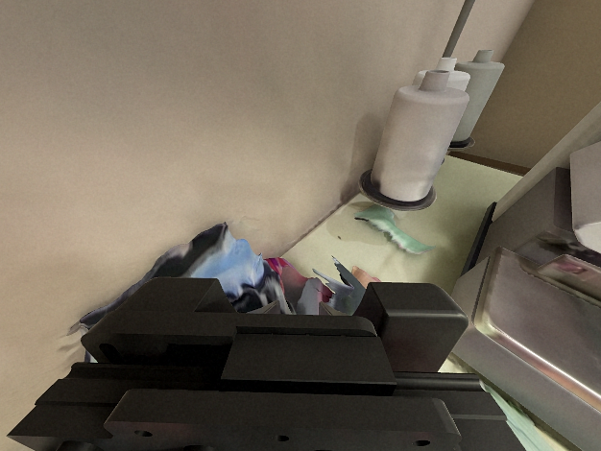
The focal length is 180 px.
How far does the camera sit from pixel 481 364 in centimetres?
19.7

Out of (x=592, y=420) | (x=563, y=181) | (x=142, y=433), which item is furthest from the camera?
(x=563, y=181)

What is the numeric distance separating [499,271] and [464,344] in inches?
3.59

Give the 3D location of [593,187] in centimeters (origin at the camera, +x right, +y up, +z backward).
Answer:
(29.3, 3.8, -17.7)

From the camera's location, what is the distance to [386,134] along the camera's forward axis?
0.274m

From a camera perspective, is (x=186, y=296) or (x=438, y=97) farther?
(x=438, y=97)

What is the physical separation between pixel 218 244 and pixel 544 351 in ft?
1.026

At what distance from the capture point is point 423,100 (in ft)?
0.706

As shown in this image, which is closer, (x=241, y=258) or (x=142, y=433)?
(x=142, y=433)

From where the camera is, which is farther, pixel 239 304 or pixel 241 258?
pixel 241 258

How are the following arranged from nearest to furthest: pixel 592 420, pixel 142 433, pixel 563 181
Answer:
pixel 142 433
pixel 592 420
pixel 563 181

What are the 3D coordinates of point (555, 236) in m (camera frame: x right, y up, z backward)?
(0.270, -0.012, -0.188)

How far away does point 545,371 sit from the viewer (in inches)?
5.88

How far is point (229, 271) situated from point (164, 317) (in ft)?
0.483

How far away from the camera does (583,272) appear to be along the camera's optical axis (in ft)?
0.535

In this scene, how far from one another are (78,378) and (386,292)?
67mm

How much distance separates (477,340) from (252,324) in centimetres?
26.3

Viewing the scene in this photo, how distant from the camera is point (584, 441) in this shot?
0.162 meters

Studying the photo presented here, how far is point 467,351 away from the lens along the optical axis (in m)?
0.203

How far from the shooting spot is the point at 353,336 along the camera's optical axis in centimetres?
3.6

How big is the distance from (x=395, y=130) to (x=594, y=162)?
0.715 feet

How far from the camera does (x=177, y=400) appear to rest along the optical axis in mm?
26

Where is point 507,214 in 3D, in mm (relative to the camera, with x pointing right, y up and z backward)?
(359, 19, -309)
